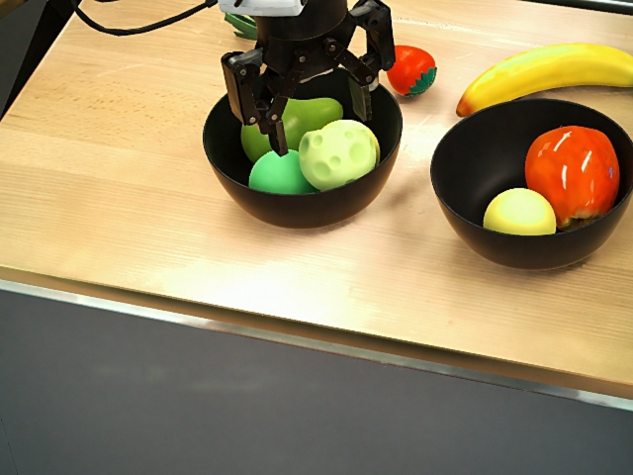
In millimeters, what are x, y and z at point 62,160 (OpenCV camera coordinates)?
(-228, -69, 1946)

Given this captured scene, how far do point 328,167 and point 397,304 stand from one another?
12.6 cm

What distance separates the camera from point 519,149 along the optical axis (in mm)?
1865

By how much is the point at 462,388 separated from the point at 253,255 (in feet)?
0.715

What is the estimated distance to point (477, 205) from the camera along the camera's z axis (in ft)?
6.051

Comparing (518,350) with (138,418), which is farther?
(138,418)

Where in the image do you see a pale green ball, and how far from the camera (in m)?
(353, 149), 1.789 m

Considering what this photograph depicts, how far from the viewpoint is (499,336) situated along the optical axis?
1.739 m

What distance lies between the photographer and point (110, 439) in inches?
77.36

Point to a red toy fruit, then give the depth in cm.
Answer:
[411,59], 193.5 cm

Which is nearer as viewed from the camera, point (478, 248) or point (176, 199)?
point (478, 248)

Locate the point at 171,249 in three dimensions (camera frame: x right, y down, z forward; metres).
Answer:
(-0.123, 0.011, 1.849)

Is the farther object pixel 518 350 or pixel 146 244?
pixel 146 244

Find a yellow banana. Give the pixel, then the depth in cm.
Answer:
(507,72), 192.5 cm

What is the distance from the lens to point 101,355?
74.12 inches

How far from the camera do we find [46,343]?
1.897m

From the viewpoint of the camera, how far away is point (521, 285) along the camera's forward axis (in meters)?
1.779

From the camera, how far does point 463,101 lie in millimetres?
1921

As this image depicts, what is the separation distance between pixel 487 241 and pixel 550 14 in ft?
1.194

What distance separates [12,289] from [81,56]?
11.50 inches
